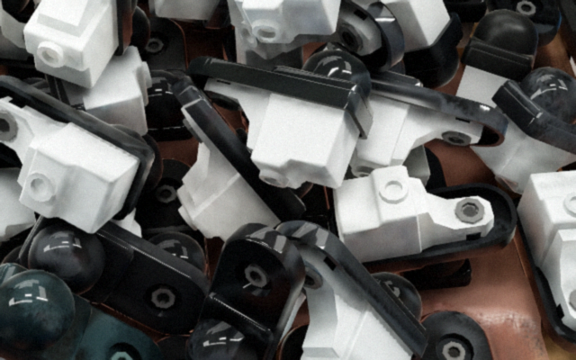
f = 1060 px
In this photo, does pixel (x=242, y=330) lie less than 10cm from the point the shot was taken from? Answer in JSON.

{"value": false}

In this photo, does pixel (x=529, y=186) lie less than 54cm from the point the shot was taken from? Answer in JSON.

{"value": true}

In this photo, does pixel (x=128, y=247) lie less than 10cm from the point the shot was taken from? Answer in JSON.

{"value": false}

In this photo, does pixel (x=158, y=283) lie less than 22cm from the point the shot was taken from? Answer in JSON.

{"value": false}

